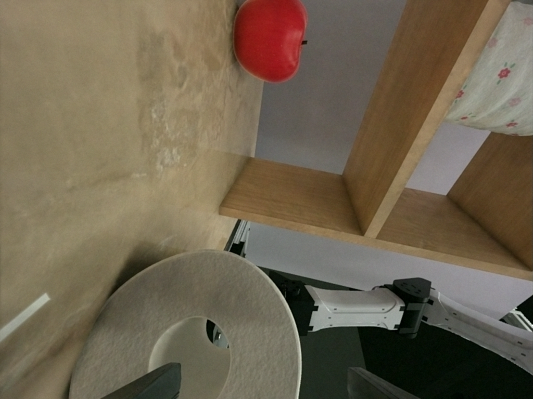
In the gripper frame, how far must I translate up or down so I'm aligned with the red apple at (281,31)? 17.4 cm up.
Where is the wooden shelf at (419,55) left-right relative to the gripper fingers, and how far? 17.1 cm right.
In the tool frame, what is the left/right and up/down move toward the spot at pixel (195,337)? 5.8 cm left, then 7.5 cm down.
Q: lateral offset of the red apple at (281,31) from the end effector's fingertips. 1.3 cm right.
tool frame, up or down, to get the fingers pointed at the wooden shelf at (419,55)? Up.
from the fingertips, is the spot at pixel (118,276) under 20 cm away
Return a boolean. True
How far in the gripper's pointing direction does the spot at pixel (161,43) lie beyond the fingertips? Approximately 7.1 cm.
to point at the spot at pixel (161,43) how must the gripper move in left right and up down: 5.6 cm left, then 13.1 cm up.
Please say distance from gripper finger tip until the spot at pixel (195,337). Approximately 11.9 cm.
